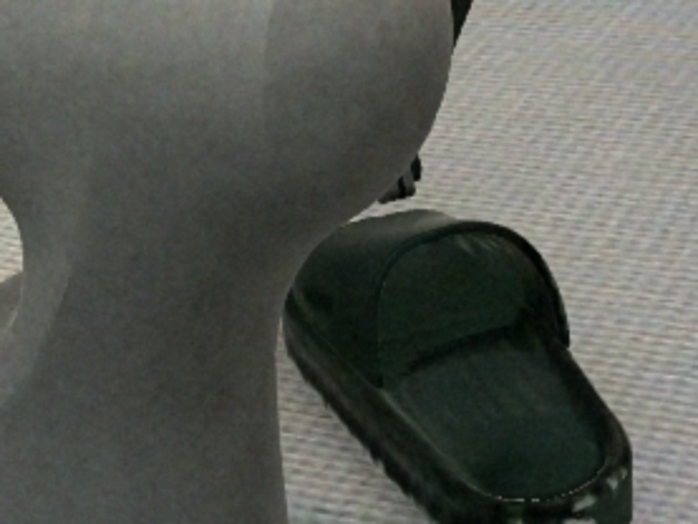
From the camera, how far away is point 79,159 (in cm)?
59.8

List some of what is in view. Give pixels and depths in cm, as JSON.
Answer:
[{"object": "dark green slipper", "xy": [517, 411], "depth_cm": 102.7}]

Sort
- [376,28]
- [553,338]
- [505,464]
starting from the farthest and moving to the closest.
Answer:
[553,338]
[505,464]
[376,28]

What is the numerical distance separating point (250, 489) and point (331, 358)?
1.218ft

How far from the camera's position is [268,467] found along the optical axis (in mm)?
709

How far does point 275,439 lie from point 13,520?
8.8cm

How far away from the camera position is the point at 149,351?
64.0 cm

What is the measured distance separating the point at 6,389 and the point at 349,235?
0.472m

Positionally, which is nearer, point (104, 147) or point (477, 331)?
point (104, 147)

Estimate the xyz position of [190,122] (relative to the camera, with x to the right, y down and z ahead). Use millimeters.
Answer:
(-40, -36, 578)

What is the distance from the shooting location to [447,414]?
1032 millimetres

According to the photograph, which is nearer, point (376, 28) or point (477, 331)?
point (376, 28)

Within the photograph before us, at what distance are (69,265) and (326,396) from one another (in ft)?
1.567

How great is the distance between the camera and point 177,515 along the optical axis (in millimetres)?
681

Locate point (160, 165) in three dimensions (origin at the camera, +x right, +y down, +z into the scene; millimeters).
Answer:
(-49, -25, 589)

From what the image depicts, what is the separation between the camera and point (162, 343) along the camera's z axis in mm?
639

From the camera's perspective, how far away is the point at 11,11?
1.946 ft

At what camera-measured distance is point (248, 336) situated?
66.1 cm
